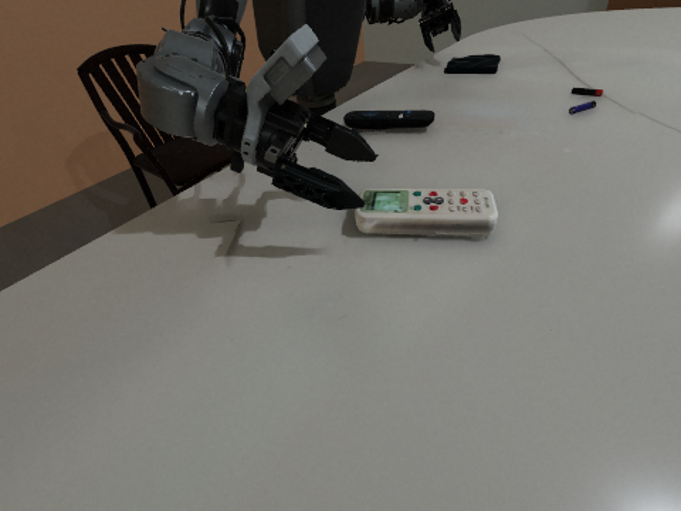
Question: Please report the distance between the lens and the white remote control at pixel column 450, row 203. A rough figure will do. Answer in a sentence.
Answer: The distance from the camera to the white remote control at pixel column 450, row 203 is 31 cm.

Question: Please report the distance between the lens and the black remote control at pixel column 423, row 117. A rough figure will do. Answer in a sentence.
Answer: The distance from the camera to the black remote control at pixel column 423, row 117 is 48 cm.

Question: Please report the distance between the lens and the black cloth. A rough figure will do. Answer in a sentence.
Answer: The distance from the camera to the black cloth is 69 cm.

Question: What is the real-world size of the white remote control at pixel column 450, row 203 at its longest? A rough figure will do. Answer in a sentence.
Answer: Measured along its longest side, the white remote control at pixel column 450, row 203 is about 13 cm.

